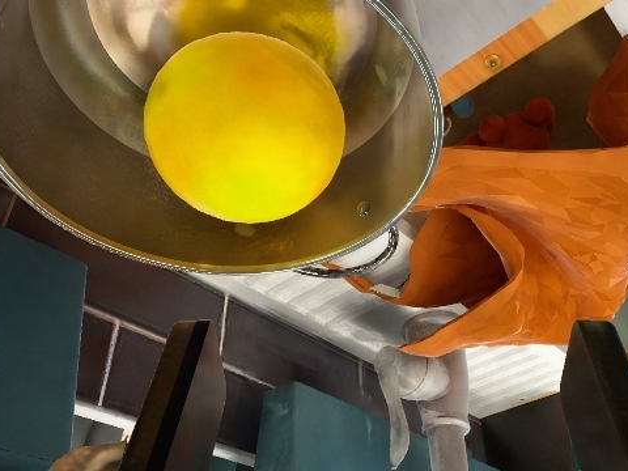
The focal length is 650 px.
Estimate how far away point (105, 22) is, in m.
0.22
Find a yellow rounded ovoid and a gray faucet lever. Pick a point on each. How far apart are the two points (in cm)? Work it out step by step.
Yellow rounded ovoid: pixel (228, 117), depth ~ 19.1 cm
Gray faucet lever: pixel (408, 383), depth ~ 39.2 cm
Difference across the image ~ 13.8 cm
Depth difference = 39.2 - 19.1 = 20.1 cm
Straight-line distance = sqrt(difference across the image**2 + depth difference**2) = sqrt(13.8**2 + 20.1**2) = 24.4 cm
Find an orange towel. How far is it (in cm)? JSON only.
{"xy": [556, 233], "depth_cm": 33.1}
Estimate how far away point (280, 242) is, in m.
0.24
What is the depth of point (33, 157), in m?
0.20
